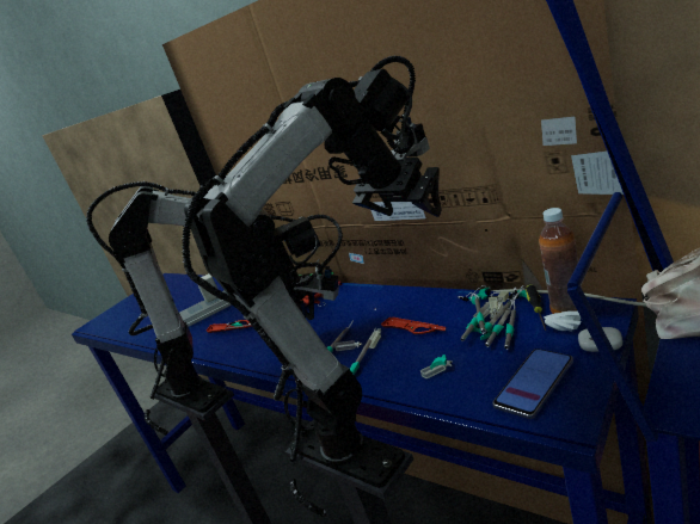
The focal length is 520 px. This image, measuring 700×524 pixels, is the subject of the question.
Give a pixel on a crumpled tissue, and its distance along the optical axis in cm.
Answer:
(554, 322), 96.0 cm

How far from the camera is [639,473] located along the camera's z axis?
3.696 ft

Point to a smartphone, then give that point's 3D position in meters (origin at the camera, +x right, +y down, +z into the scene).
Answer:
(520, 393), at (0.273, 0.211, 0.843)

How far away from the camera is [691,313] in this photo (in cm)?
84.5

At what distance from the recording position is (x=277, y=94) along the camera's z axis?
1.24m

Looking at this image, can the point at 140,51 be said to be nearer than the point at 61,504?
Yes

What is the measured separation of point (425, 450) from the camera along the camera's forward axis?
1.54 metres

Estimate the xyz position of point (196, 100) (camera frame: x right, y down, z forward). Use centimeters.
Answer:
(-42.2, -44.4, 143.1)

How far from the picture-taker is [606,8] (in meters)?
0.83

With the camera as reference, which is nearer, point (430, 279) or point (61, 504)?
point (430, 279)

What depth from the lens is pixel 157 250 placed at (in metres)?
2.29

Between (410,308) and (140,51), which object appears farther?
(140,51)

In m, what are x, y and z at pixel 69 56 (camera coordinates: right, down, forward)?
(-1.225, -0.899, 2.266)

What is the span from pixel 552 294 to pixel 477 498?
2.890 feet

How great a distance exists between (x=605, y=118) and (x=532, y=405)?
1.502 feet

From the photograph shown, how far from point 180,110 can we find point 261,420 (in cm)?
131.1

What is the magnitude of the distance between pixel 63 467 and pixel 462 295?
6.976ft

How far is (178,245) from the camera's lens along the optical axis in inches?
84.37

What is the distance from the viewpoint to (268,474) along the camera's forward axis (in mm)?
1932
